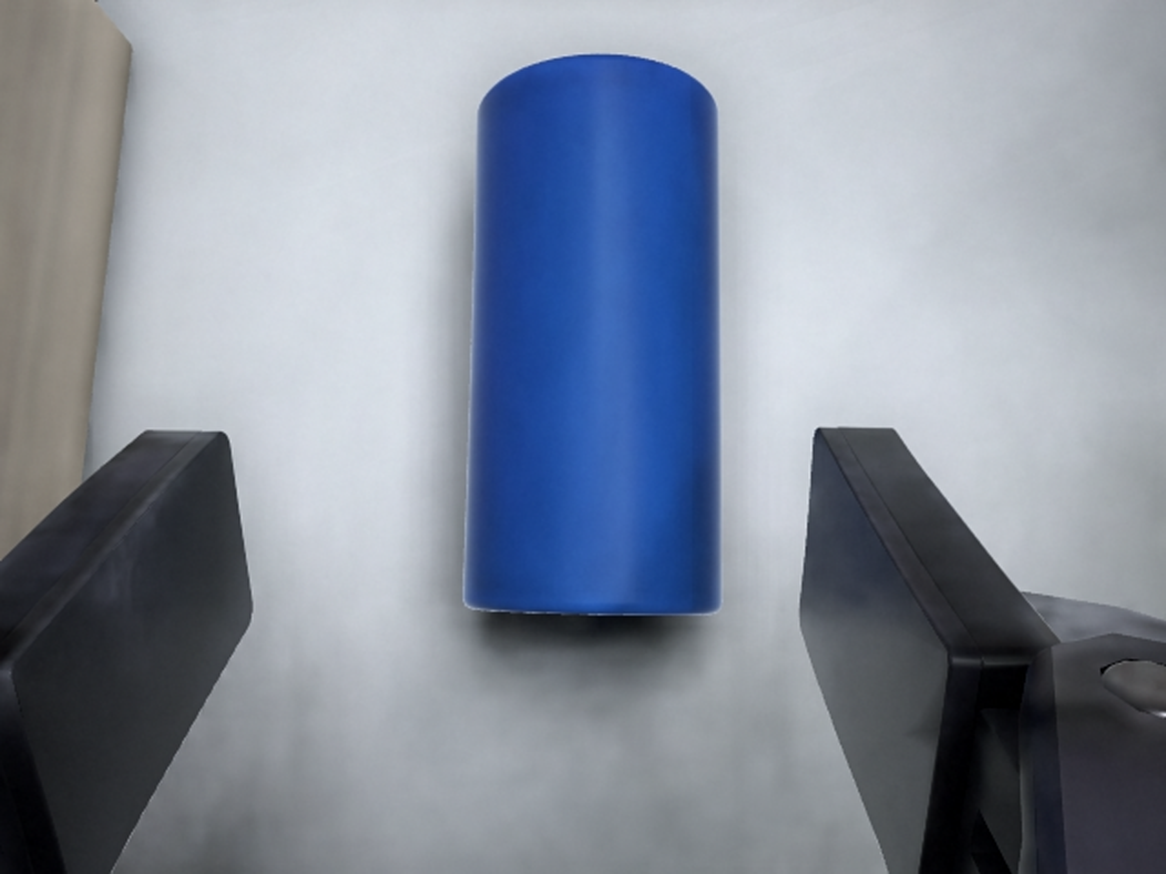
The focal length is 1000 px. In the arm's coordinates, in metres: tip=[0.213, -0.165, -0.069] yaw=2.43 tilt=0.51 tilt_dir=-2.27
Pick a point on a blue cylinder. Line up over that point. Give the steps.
Blue cylinder: pixel (614, 372)
Going straight down, the gripper lands at: (530, 514)
Error right in the picture ≈ 0.009 m
Error up in the picture ≈ 0.014 m
Picture right, in the arm's axes = (cos(yaw), sin(yaw)) = (cos(2.43), sin(2.43)) = (-0.757, 0.653)
Picture up, in the arm's axes = (-sin(yaw), cos(yaw)) = (-0.653, -0.757)
Move = error right × picture right + error up × picture up = 0.009 × (-0.757, 0.653) + 0.014 × (-0.653, -0.757) = (-0.016, -0.005) m
New position = tip + move = (0.213, -0.165) + (-0.016, -0.005) = (0.197, -0.170) m
Length of the move = √((-0.016)² + (-0.005)²) = 0.017 m
Lined up before moving (within 0.02 m)? 0.017 < 0.02, so yes
